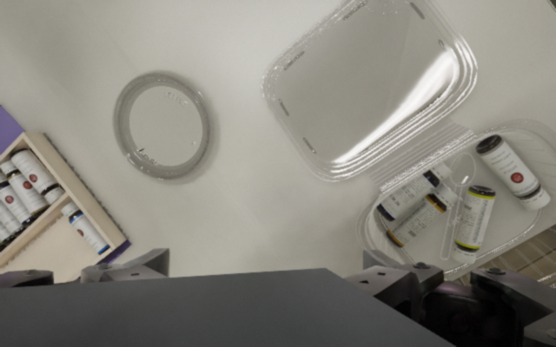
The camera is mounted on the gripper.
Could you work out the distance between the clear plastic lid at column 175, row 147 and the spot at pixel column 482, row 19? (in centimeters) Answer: 34.0 cm
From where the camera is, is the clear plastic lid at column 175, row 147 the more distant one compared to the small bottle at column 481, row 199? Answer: Yes
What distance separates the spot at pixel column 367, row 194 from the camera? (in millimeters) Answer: 367 mm
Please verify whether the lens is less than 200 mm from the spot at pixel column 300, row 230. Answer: No
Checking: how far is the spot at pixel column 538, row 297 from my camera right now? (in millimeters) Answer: 77 mm
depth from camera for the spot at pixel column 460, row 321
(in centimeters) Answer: 9.9 cm
